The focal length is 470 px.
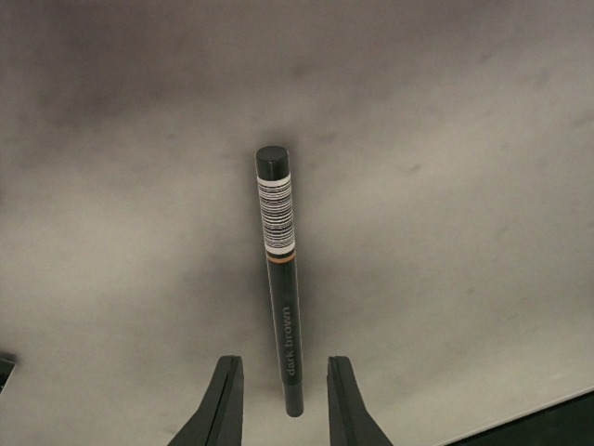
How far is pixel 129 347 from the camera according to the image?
0.678 feet

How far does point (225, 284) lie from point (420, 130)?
0.095 metres

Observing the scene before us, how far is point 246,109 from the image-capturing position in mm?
143

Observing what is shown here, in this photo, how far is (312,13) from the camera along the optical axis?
128 mm

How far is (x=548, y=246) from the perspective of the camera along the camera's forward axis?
0.181m

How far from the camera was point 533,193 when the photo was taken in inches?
6.53

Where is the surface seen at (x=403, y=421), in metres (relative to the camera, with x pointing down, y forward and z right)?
(0.106, 0.251, 0.057)

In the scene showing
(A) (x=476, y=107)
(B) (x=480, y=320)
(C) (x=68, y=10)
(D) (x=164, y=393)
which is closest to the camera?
(C) (x=68, y=10)

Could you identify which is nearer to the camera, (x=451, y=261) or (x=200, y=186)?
(x=200, y=186)

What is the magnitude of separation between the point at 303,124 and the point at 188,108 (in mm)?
35

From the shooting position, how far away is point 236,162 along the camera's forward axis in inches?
6.06

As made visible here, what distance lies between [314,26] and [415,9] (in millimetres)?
28

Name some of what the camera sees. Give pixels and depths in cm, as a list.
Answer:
- long dark makeup pencil [279,268]: 16.8 cm

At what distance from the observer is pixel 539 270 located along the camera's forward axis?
0.618ft

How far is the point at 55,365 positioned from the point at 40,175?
10.3cm

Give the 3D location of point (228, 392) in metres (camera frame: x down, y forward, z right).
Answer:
(0.050, 0.137, -0.020)

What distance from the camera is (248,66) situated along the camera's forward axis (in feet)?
0.444
